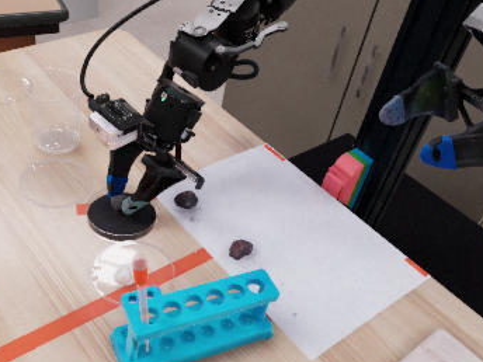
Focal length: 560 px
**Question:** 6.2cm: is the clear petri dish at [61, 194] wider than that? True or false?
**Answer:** true

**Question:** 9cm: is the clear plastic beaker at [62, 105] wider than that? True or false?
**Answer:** false

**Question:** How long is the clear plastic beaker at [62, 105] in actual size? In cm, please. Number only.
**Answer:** 11.4

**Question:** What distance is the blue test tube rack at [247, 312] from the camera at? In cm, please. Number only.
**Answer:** 59.3

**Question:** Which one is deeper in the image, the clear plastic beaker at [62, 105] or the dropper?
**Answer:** clear plastic beaker

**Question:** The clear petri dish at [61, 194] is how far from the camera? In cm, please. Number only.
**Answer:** 71.2

